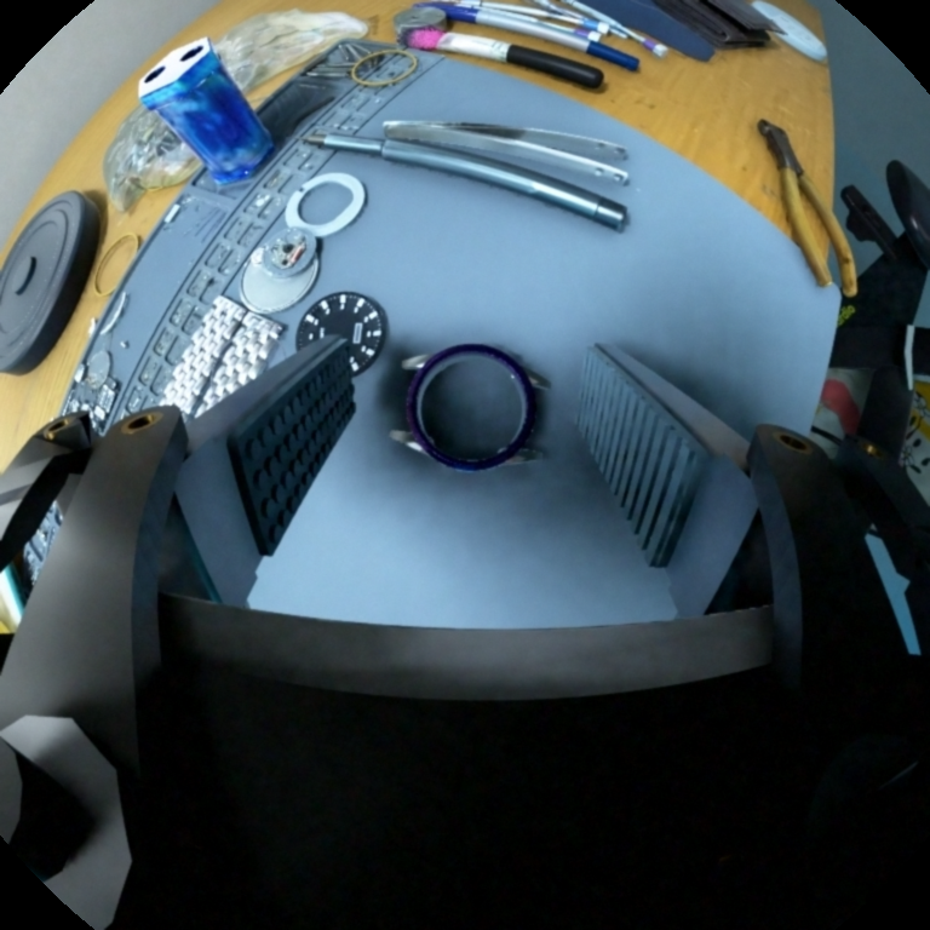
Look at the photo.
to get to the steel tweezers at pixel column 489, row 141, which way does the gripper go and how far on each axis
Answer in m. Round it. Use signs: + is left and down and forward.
(-0.01, -0.08, 0.06)

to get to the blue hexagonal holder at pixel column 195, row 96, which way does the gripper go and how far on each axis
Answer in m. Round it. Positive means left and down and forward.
(0.09, -0.11, 0.02)

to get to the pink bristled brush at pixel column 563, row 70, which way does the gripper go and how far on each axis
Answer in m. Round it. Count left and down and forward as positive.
(-0.04, -0.13, 0.09)

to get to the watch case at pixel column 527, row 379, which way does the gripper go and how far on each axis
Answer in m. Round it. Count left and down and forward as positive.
(-0.02, 0.00, 0.01)

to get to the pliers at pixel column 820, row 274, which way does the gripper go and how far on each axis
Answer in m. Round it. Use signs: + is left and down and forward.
(-0.16, -0.05, 0.05)

